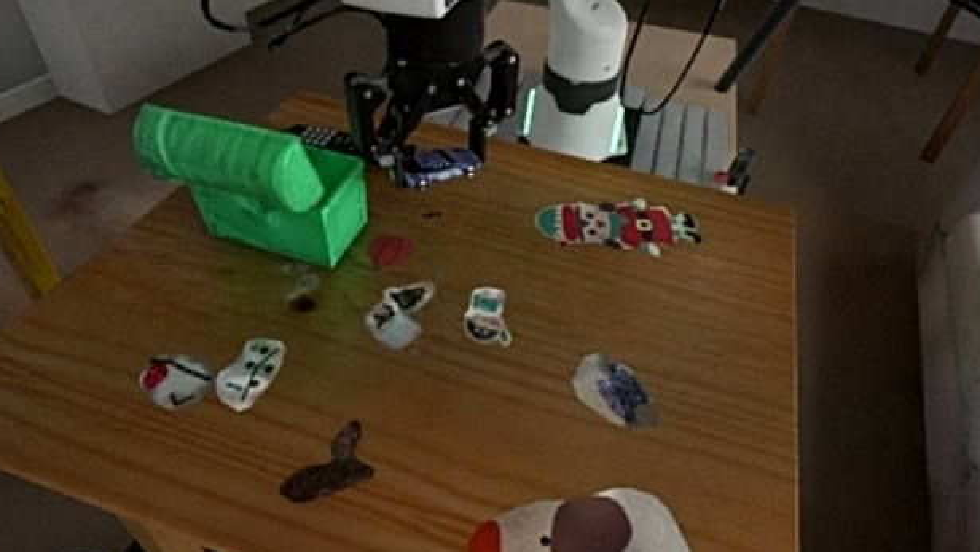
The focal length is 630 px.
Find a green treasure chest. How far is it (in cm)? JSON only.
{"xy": [311, 198], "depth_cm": 49.7}
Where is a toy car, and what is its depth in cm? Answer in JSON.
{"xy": [448, 161], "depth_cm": 54.0}
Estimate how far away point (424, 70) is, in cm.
47.1
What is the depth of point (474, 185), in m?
0.670
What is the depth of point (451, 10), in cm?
42.2
